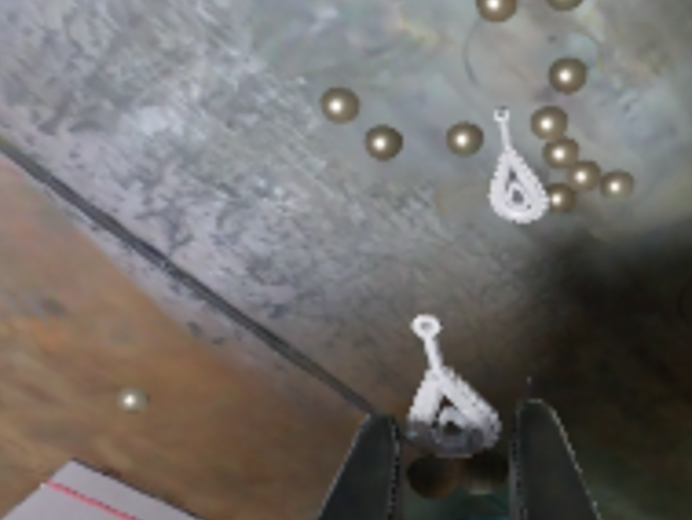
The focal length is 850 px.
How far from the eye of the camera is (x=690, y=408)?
0.636 feet

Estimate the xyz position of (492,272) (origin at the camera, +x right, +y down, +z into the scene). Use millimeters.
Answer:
(30, 2, 169)

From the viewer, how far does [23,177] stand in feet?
0.535

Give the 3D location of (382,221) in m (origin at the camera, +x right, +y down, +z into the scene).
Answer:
(0.007, -0.008, 0.162)

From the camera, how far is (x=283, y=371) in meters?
0.195

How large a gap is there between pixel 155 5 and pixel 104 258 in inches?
2.25

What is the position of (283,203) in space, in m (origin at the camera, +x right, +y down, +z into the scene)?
(-0.011, -0.011, 0.162)

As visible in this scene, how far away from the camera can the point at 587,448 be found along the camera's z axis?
207mm

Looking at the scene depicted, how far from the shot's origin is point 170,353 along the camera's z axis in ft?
0.634

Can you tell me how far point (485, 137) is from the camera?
0.481 feet

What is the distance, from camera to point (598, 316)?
0.575ft

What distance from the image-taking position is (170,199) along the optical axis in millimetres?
163

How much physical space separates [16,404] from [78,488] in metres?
0.030

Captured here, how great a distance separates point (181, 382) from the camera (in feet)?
0.655
